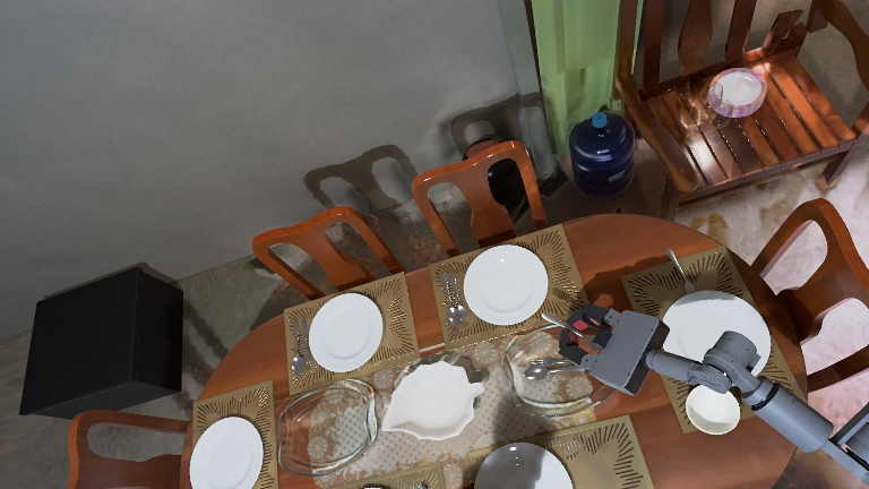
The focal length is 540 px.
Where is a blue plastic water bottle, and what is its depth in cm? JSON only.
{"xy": [611, 160], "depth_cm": 225.7}
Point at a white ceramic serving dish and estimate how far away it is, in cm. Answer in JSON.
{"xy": [420, 400], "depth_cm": 160.3}
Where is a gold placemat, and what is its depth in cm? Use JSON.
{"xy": [662, 298], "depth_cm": 153.0}
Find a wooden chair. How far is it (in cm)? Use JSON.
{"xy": [318, 243], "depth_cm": 170.2}
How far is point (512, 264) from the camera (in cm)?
169.8
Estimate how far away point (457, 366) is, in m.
1.621
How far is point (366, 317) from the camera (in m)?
1.767
